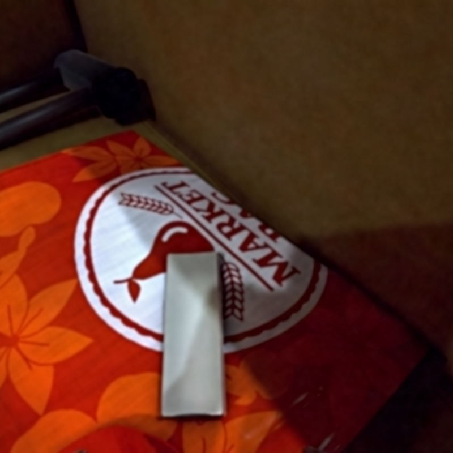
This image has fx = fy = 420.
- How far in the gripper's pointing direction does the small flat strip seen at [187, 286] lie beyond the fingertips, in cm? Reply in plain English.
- Along where the gripper points, the separation between its tips and the small flat strip seen at [187, 286] is 10.7 cm.
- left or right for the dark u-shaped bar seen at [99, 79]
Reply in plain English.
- Relative to the end effector, the dark u-shaped bar seen at [99, 79] falls on the left.
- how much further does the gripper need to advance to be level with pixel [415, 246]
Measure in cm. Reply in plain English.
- The gripper's remaining advance to be level with pixel [415, 246] is 7.9 cm.
